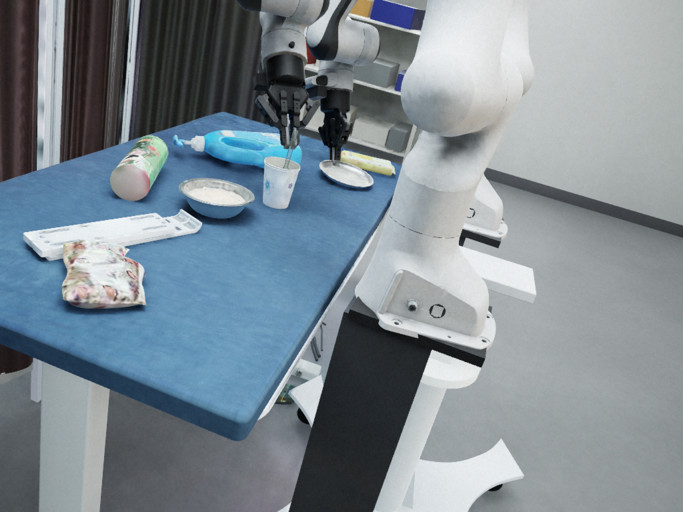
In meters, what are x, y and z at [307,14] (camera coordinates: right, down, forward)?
(-0.062, -0.446, 1.081)

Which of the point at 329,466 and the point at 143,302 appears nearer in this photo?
the point at 143,302

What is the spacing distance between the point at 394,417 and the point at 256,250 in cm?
35.2

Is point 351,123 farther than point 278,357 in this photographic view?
Yes

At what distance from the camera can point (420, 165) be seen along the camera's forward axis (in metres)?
0.799

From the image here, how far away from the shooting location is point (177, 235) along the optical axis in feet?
3.144

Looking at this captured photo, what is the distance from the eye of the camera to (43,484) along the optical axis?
0.911 metres

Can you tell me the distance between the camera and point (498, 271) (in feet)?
3.610

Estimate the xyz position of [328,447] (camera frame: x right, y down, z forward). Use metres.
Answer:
(-0.022, 0.319, 0.974)

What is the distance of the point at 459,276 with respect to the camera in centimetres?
83.6

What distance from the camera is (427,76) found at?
2.212ft

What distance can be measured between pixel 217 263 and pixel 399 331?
0.995ft

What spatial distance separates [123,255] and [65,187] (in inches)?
11.35

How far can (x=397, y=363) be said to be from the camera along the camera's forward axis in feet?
2.880

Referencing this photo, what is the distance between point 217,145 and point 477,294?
2.360 feet

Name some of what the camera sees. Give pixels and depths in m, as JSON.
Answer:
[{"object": "bowl", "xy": [219, 209], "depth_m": 1.032}, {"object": "green chips can", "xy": [153, 153], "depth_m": 1.108}, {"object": "white slotted bracket", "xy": [152, 229], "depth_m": 0.923}]

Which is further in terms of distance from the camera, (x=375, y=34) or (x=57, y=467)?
(x=375, y=34)

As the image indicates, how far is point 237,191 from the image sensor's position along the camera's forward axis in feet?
3.688
